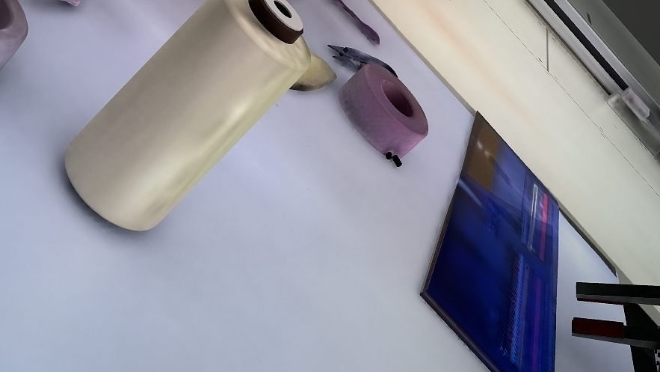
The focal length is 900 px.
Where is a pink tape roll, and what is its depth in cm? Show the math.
Position in the image: (386, 112)
Endpoints: (350, 77), (416, 144)
Size in the image = √((416 - 350)² + (144 - 77)²) = 94 px
Actual size ≈ 8.0 cm
Distance = focal length · actual size / size in the image = 900 · 8.0 / 94 = 76.6 cm
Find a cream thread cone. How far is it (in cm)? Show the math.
Position in the image: (159, 127)
Endpoints: (90, 207), (288, 2)
Size in the image = √((288 - 90)² + (207 - 2)²) = 285 px
Actual size ≈ 12.9 cm
Distance = focal length · actual size / size in the image = 900 · 12.9 / 285 = 40.7 cm
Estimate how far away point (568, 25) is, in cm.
201.8
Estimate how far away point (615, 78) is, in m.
2.033
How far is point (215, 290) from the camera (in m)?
0.462
